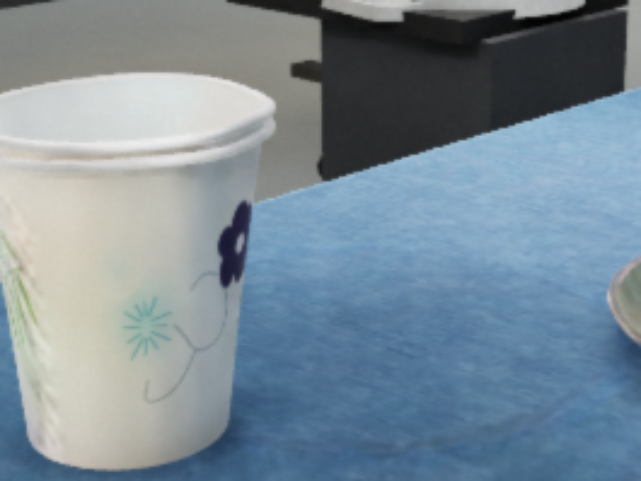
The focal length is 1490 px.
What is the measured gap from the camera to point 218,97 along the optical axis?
39.0 centimetres

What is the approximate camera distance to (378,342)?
44.2 cm

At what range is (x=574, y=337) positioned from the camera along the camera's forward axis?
0.442 m

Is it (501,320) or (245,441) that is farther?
(501,320)

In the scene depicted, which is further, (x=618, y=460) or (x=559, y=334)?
(x=559, y=334)

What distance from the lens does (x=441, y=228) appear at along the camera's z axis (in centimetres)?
53.8

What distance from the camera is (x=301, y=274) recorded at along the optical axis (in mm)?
496

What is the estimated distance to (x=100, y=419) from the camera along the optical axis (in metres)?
0.364

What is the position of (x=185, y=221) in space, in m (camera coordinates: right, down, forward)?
(-0.031, -0.005, 0.347)

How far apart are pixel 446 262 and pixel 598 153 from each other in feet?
0.494

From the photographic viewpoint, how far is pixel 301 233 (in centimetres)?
53.5

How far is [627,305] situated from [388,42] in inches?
19.43

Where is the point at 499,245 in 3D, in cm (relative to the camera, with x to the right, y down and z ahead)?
(6.3, 0.2, 52.0)

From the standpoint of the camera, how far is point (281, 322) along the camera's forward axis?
457 mm

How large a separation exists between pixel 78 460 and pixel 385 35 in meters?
0.577

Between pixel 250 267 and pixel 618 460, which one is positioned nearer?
pixel 618 460

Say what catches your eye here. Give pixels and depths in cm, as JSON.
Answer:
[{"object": "white paper cup", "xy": [117, 233], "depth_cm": 34.3}]

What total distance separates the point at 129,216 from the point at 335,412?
89mm
